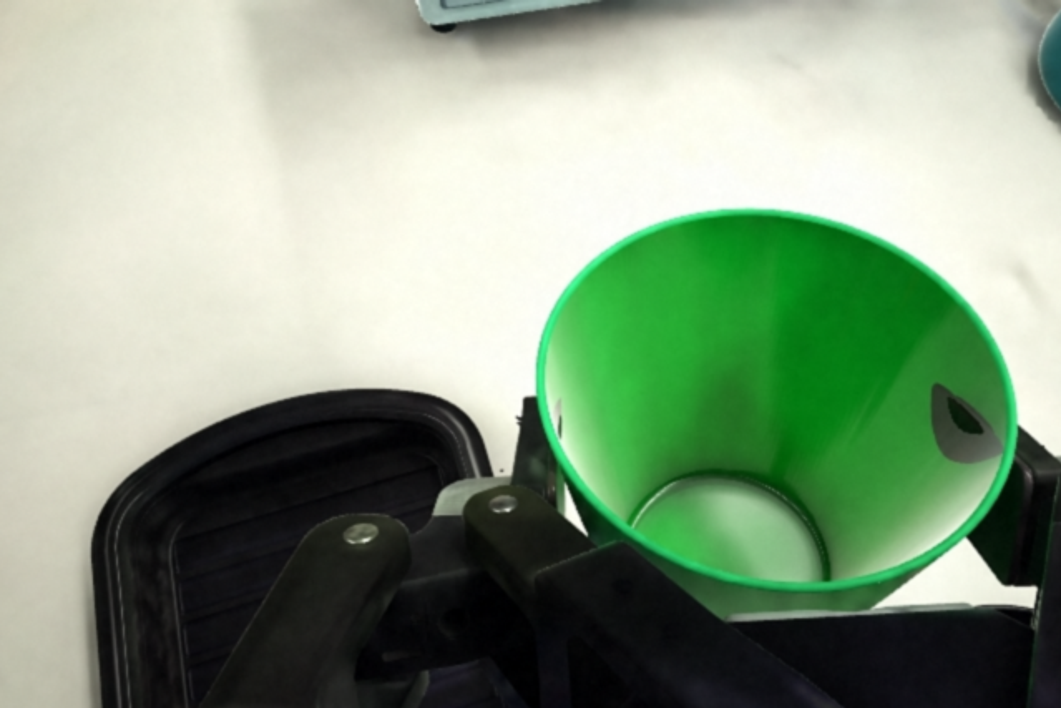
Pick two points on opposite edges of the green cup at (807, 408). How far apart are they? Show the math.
Real size: about 7.8 cm
Edge pixels: (543, 424), (1014, 396)
Size in the image = sqrt((1014 - 543)^2 + (424 - 396)^2) = 472 px
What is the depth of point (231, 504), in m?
0.36
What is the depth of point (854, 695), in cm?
8.5
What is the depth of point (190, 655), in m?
0.33
